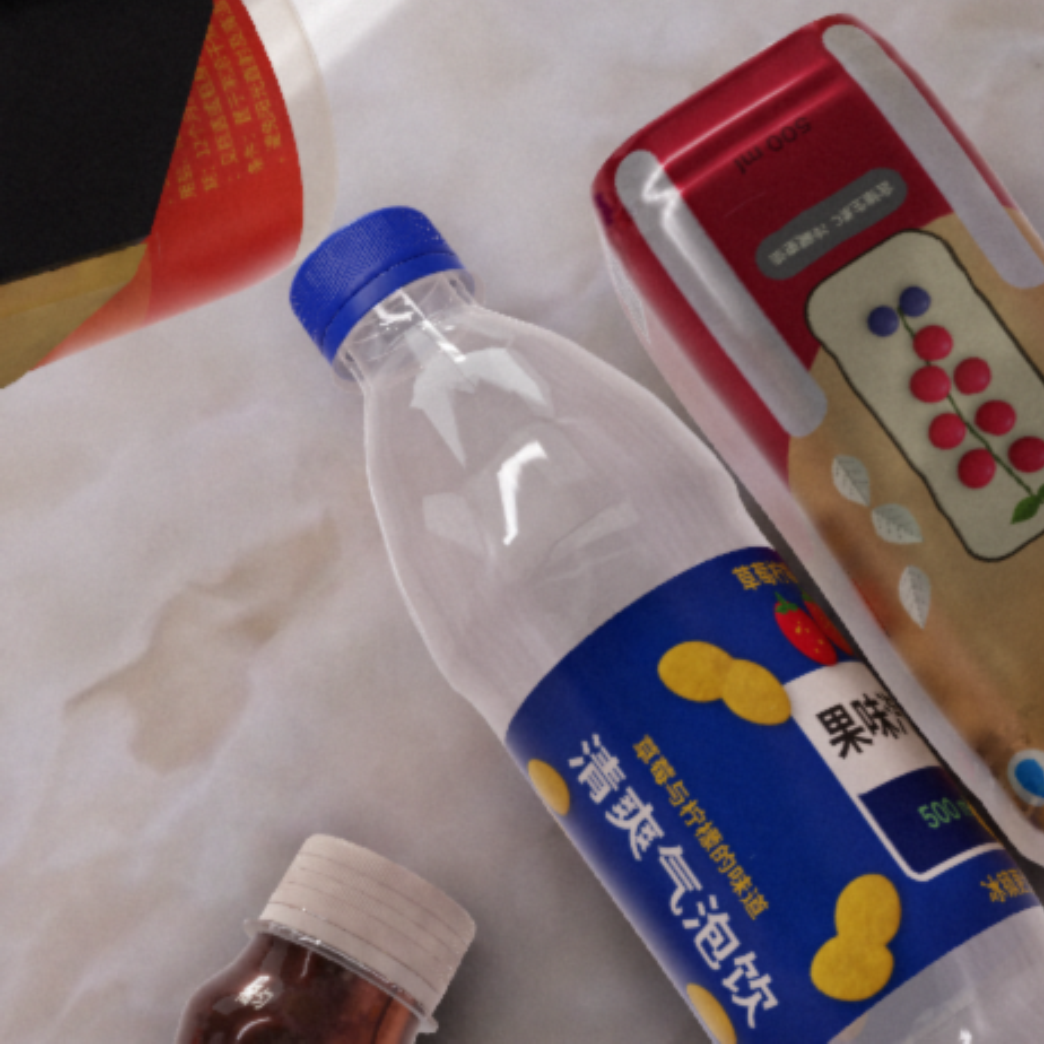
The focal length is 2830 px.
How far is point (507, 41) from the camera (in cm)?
56.4
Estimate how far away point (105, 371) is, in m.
0.550
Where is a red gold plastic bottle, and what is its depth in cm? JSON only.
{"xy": [979, 475], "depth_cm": 46.2}
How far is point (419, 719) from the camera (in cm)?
52.3
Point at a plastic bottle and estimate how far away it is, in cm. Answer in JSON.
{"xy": [690, 823], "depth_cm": 45.3}
